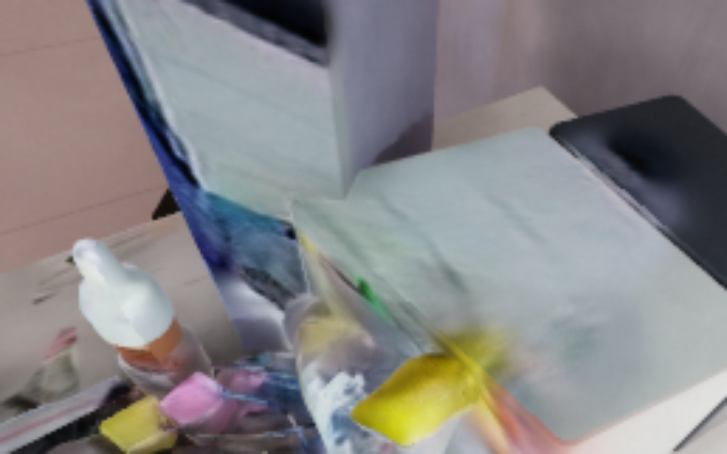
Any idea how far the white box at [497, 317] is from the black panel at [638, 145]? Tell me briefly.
7.1 centimeters
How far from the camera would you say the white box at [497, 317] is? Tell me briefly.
10.7 centimeters or so.
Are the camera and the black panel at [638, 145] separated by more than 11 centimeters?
Yes
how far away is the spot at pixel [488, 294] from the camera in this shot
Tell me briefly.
Maybe 11.1 centimeters.
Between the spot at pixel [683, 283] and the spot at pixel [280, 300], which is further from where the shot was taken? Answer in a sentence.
The spot at pixel [280, 300] sits farther back.
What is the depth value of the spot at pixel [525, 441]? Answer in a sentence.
The depth is 9.6 centimeters.
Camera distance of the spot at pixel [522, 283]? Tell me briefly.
Close to 11.3 centimeters.
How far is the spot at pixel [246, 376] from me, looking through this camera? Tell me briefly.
About 15.5 centimeters.
